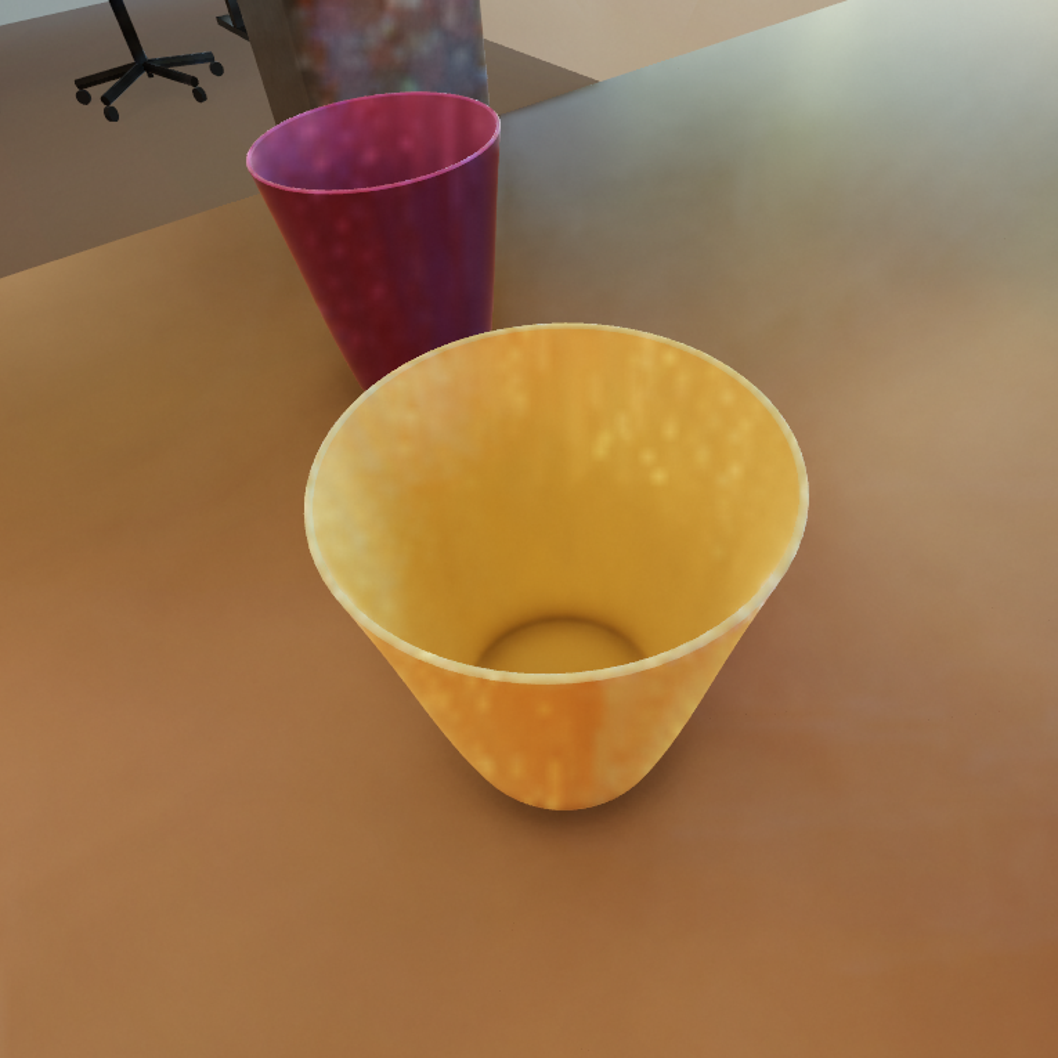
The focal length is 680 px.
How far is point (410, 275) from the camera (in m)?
0.204
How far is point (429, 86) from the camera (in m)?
0.489
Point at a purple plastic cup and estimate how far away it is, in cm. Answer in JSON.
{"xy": [411, 291], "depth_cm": 20.8}
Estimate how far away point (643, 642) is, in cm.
17.4
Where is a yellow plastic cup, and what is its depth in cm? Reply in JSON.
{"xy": [599, 559], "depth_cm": 16.8}
